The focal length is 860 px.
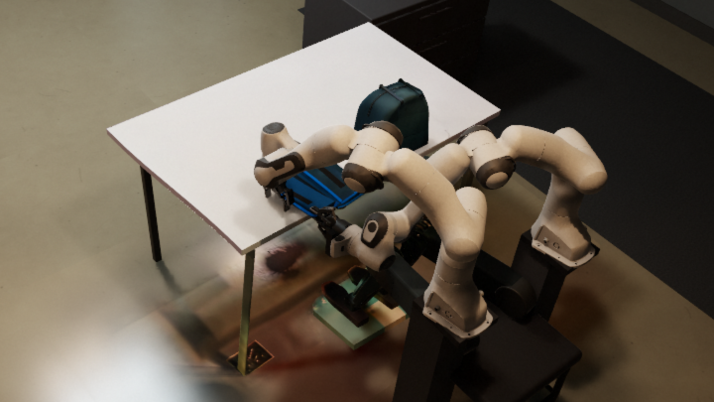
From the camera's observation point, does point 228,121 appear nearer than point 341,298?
Yes

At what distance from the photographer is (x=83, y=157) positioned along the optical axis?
4.12 metres

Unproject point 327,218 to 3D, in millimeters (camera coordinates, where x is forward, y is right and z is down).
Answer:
(2800, -95, 58)

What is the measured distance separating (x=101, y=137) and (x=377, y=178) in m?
2.34

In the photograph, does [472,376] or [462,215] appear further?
[472,376]

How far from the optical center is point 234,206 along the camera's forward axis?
2.90 metres

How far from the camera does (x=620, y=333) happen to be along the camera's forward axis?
3.63m

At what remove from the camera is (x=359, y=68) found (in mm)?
3572

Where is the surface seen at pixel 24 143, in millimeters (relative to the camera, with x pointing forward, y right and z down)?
(4153, -1606, -278)

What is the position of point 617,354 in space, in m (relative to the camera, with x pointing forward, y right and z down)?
(3.546, 1.068, 0.631)

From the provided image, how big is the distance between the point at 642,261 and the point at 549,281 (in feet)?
3.86

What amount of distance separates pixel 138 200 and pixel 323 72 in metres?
1.09

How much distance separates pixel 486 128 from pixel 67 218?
2.09 m

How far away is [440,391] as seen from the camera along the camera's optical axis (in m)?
2.89

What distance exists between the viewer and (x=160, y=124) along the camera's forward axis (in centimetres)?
318.4

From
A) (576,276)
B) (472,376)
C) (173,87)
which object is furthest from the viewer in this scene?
(173,87)

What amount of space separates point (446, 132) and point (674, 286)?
1364 millimetres

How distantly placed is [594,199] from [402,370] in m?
1.78

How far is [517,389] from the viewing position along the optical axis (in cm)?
282.1

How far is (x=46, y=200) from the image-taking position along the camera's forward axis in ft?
12.75

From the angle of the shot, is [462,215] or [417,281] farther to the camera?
[417,281]

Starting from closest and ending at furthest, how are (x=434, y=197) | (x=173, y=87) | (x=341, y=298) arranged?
(x=434, y=197) < (x=341, y=298) < (x=173, y=87)

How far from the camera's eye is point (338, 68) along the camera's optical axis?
3557 millimetres
